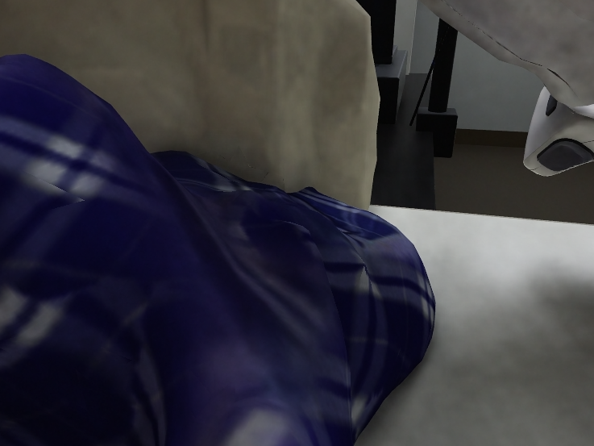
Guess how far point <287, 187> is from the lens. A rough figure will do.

~32 centimeters

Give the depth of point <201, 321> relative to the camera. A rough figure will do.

~14 centimeters

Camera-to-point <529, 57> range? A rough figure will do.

~24 centimeters

